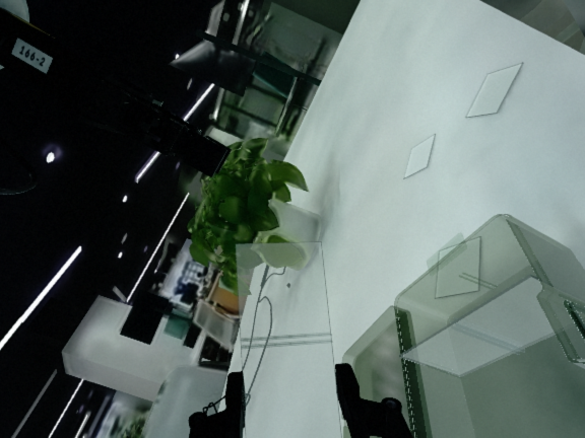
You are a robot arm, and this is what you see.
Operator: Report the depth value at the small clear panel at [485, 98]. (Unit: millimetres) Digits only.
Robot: 357
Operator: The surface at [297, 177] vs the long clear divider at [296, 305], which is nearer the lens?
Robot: long clear divider at [296, 305]
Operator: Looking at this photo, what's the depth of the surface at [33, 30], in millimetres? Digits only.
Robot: 156
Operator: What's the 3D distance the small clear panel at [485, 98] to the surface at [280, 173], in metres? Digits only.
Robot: 0.432
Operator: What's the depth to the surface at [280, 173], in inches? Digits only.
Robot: 28.6
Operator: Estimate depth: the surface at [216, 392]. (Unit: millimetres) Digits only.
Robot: 1124
